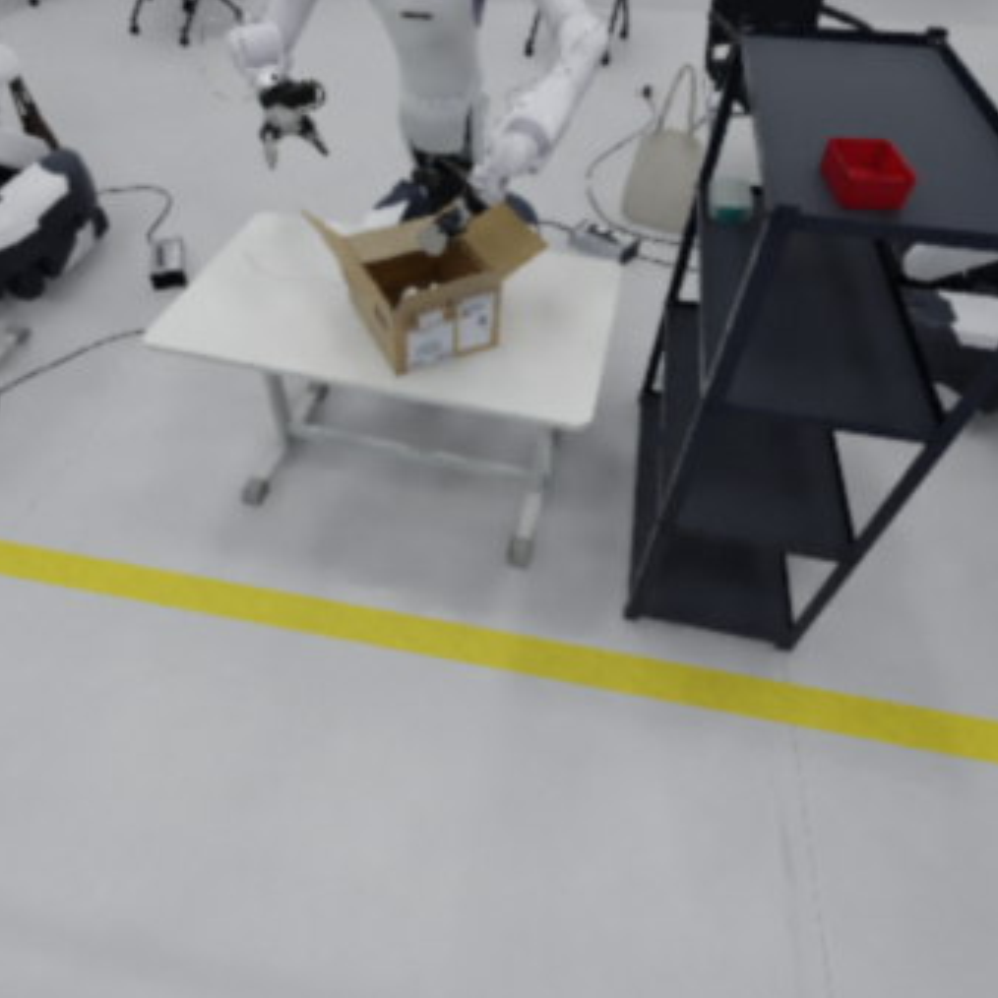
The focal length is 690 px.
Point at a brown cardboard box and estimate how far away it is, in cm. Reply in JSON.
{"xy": [450, 308], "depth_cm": 136.3}
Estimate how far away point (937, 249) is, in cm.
195.3
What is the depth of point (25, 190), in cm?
252.5
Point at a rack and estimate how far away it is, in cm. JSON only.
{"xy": [727, 426], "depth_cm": 163.2}
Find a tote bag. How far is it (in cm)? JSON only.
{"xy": [648, 187], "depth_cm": 283.3}
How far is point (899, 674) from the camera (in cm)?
158.9
